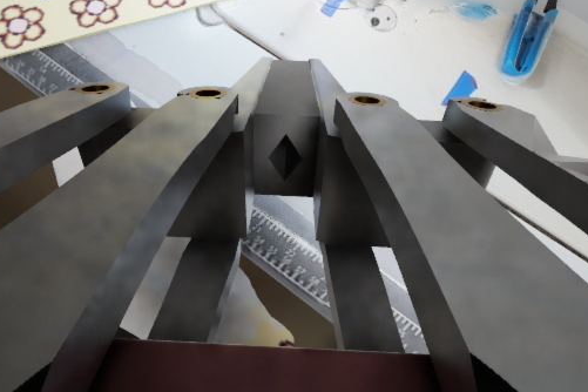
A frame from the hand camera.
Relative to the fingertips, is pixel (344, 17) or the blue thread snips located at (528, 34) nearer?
pixel (344, 17)
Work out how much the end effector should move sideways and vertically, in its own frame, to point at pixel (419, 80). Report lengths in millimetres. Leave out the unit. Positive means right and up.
90, -20
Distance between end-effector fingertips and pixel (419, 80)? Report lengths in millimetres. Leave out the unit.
136
